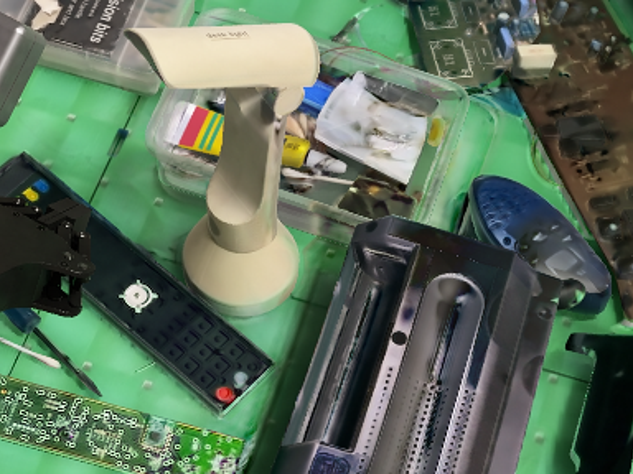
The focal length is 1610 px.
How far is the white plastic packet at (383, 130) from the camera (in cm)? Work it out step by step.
True span: about 6.4 cm
Opposite edges: (328, 98), (420, 151)
Span in the image = sqrt((420 - 328)^2 + (151 - 98)^2) = 106 px
Distance from the camera = focal length * true span / span in the image = 1610 * 6.4 / 106 = 97.2 cm
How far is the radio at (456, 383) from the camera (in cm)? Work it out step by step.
True span: about 12.1 cm
Opposite edges: (318, 336), (532, 410)
Span in the image = sqrt((532 - 318)^2 + (410 - 336)^2) = 226 px
Distance from the camera = focal length * true span / span in the image = 1610 * 12.1 / 226 = 86.2 cm
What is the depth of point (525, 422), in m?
0.83
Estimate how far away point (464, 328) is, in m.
0.86
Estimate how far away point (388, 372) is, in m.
0.83
